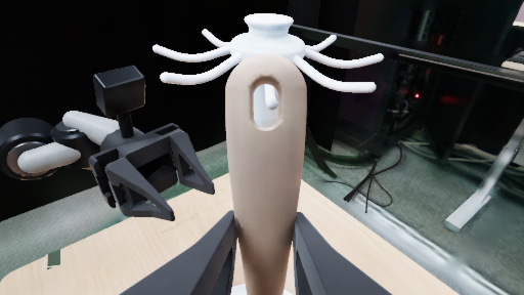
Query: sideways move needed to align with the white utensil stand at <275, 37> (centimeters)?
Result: right: 0.3 cm
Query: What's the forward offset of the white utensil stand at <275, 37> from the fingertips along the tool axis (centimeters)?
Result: 4.9 cm
